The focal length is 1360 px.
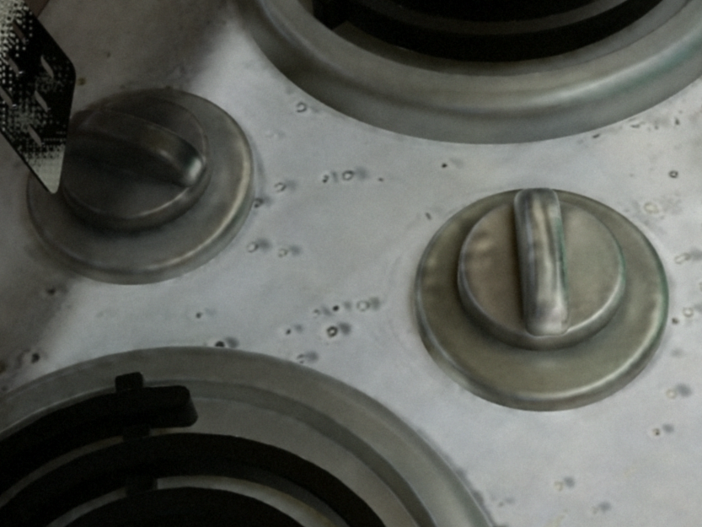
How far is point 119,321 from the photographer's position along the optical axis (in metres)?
0.293

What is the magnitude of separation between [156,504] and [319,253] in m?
0.074

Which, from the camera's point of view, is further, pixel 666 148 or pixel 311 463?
pixel 666 148

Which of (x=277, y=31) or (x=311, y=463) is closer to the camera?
(x=311, y=463)

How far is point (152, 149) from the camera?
29.3cm

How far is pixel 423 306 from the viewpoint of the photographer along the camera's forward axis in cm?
28.3

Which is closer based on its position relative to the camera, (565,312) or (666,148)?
(565,312)

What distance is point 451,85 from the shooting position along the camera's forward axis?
308mm

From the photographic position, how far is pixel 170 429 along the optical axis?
0.894 feet

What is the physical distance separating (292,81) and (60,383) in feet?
0.319

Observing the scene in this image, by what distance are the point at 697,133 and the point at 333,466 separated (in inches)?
4.54

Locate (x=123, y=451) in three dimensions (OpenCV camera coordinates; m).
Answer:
(-0.043, 0.035, 0.255)

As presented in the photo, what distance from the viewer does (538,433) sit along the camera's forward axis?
0.270 m

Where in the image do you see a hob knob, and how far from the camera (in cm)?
[156,158], 29.4 cm

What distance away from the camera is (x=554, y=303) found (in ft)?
0.877

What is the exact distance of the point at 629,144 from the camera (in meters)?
0.309

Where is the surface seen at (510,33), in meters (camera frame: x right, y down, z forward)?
(0.036, -0.052, 0.307)

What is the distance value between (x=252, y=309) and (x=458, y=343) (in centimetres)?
4.6
